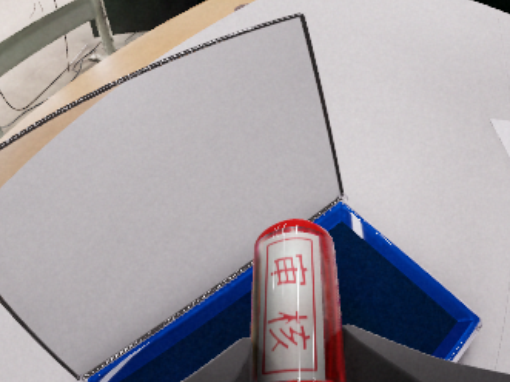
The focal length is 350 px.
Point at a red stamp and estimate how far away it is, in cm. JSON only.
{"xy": [282, 281], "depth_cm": 6.8}
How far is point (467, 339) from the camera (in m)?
0.115
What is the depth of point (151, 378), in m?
0.109
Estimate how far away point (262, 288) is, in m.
0.071
